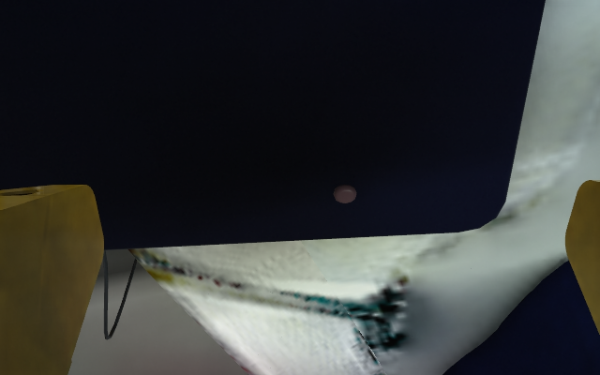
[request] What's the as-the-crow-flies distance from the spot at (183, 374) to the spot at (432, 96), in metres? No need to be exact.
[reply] 1.00m
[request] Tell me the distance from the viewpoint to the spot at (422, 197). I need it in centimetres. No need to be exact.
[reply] 16cm
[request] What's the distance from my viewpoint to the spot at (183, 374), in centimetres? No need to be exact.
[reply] 103cm
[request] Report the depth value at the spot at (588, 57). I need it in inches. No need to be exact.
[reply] 5in
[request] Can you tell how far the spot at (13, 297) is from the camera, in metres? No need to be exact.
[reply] 0.07m
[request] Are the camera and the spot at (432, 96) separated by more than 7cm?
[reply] yes
